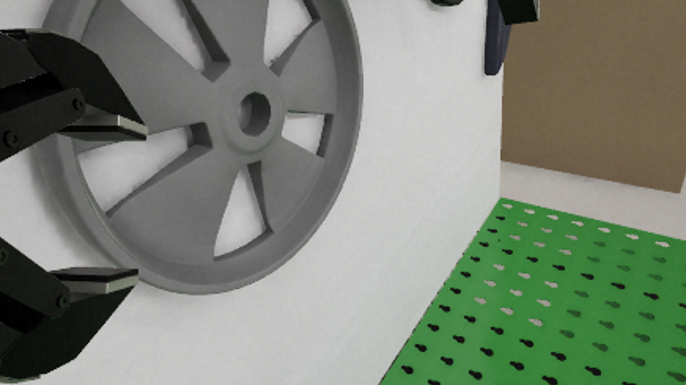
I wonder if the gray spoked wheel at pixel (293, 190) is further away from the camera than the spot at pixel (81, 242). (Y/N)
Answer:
Y
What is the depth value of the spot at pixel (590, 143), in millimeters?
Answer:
1617 millimeters
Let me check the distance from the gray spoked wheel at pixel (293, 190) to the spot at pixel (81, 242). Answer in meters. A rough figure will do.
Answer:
0.19 meters
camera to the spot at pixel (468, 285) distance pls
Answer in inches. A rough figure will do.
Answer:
34 inches
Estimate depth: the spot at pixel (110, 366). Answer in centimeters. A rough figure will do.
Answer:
32 centimeters
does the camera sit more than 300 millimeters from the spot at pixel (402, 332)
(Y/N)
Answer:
Y
